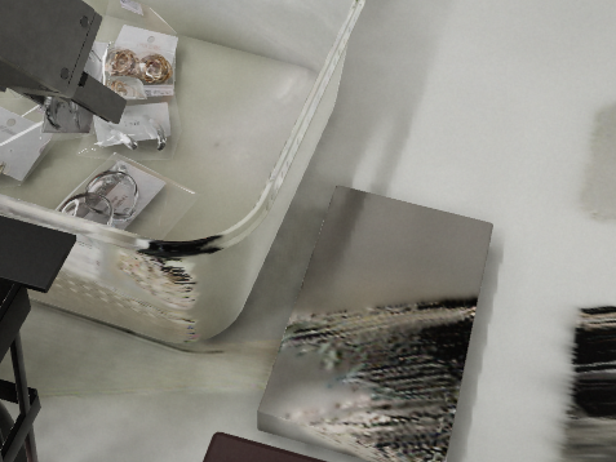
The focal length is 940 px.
Input: So which is further, point 182,87 or point 512,367?
Output: Point 182,87
Input: Point 185,12 closer than the flat grey block near 381,301?
Output: No
Input: Distance of point 277,435 from the lens? I need it in centimeters.
Output: 54 centimetres
